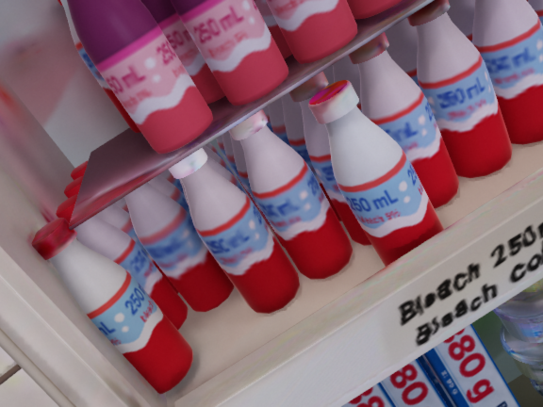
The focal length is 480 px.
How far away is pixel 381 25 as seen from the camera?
311 mm

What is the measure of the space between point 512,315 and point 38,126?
52.0 centimetres

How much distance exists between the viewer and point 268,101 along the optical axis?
30.2cm

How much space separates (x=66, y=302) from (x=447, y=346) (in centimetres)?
43.4

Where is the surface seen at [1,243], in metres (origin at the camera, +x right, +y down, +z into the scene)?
(-0.146, 0.022, 0.254)

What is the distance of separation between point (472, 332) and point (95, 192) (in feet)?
1.468

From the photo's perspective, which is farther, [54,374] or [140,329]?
[140,329]

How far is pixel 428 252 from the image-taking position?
28.9cm

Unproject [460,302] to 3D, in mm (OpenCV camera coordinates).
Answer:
(112, 59, 292)

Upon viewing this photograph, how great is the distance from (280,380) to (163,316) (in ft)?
0.340

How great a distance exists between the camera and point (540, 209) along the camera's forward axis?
28.3 centimetres

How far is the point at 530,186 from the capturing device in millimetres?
293

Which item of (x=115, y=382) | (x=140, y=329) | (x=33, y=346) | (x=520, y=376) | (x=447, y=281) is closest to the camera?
(x=33, y=346)

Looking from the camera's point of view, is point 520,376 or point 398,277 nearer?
point 398,277

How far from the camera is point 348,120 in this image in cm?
28.6

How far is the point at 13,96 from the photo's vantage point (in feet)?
1.376

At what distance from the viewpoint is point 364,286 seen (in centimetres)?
29.2

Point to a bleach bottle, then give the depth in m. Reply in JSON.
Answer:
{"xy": [403, 205], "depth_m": 0.301}
